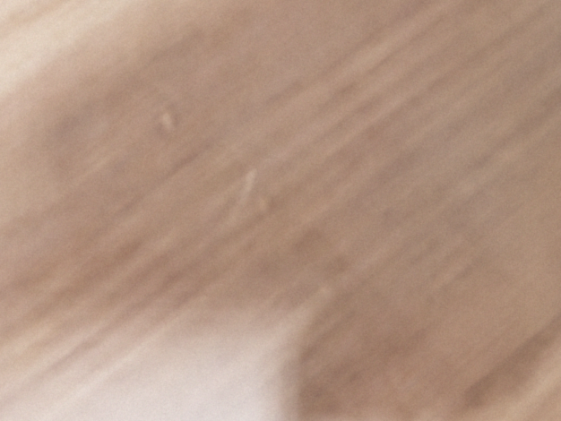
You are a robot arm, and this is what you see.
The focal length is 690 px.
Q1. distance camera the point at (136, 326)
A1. around 133 mm

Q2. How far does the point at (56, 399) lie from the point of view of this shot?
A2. around 130 mm

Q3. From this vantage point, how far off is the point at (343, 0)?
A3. around 144 mm

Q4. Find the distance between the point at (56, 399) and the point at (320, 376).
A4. around 51 mm

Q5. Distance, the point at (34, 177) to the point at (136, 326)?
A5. around 36 mm

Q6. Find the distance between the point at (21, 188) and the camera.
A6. around 135 mm

